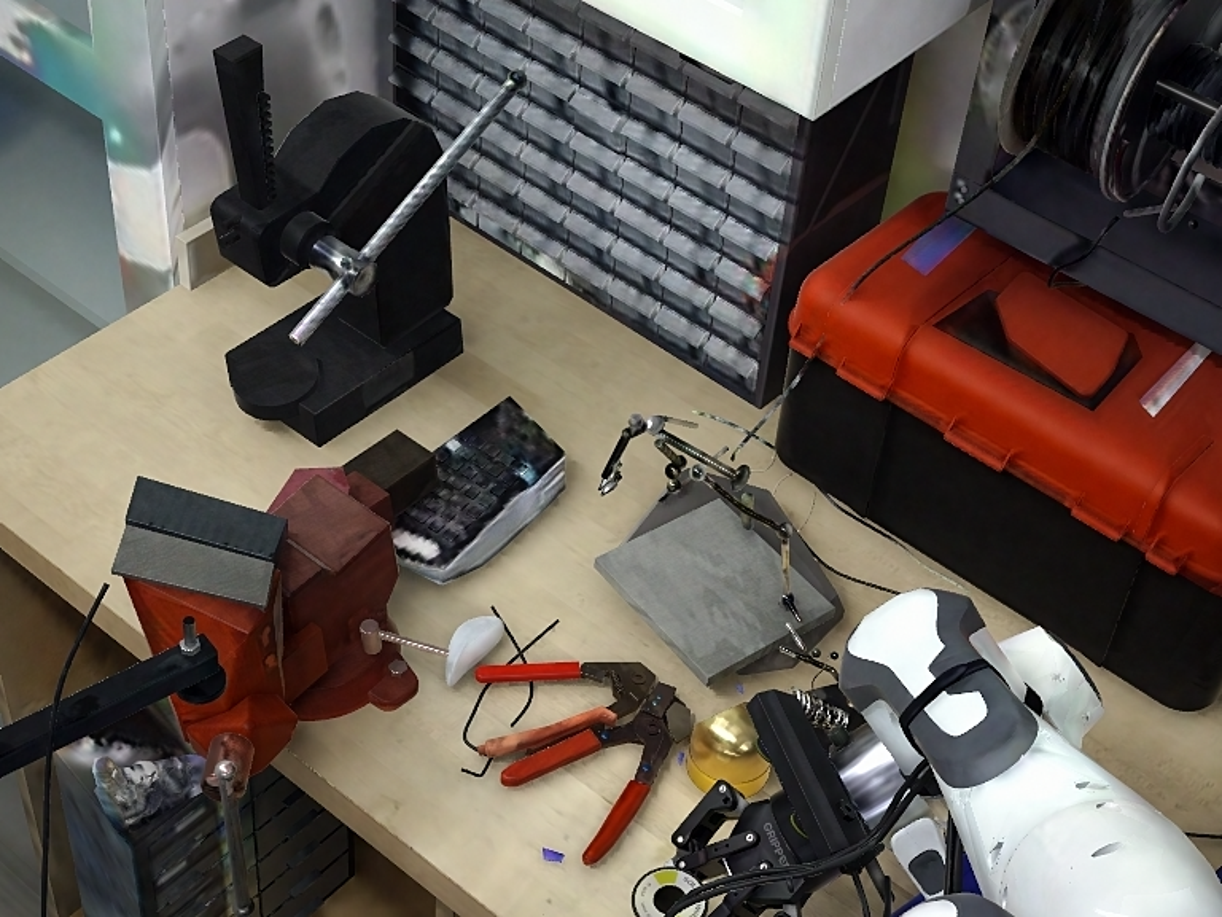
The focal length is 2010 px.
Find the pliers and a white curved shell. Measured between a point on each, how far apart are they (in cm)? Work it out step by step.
Pliers: pixel (626, 682), depth ≈ 164.8 cm
White curved shell: pixel (479, 634), depth ≈ 164.5 cm
Gap across the image ≈ 12.6 cm
Depth gap = 164.8 − 164.5 = 0.3 cm
Distance = √(gap across the image² + depth gap²) = √(12.6² + 0.3²) = 12.6 cm
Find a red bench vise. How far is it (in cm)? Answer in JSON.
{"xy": [182, 548], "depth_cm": 151.2}
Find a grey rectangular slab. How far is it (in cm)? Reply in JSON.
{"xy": [699, 602], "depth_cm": 167.8}
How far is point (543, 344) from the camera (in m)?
1.959
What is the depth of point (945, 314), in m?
1.697
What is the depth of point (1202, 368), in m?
1.670
